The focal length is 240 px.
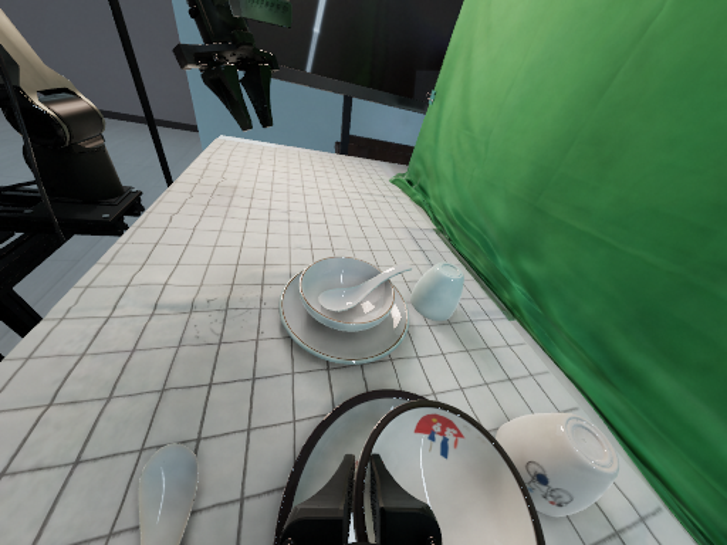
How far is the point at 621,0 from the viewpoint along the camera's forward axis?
29.8 cm

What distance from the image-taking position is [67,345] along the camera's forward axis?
236mm

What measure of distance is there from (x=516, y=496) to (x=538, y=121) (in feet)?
1.638

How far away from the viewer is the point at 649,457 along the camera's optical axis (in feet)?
0.867

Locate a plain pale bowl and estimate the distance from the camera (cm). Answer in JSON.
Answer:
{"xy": [351, 274], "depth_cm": 36.4}

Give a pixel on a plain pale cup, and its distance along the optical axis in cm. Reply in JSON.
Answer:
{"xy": [433, 290], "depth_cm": 34.4}

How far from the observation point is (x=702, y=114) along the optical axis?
240 mm

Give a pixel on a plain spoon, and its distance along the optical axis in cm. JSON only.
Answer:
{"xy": [342, 298], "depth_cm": 33.6}

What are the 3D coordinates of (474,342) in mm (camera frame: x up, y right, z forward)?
(-103, 164, 349)

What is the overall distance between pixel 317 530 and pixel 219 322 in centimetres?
25.6

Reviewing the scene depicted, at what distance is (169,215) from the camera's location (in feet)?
1.406

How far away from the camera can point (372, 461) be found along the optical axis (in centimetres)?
14.6

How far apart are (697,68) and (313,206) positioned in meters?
0.568

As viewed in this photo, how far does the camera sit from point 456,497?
17.1 cm

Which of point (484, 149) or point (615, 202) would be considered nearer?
point (615, 202)

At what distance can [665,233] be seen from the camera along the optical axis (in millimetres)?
263

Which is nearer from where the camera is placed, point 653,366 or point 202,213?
point 653,366

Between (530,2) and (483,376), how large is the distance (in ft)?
2.069

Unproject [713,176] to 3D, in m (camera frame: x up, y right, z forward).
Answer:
(0.094, 0.344, 0.234)

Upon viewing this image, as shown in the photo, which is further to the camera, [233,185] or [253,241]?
[233,185]
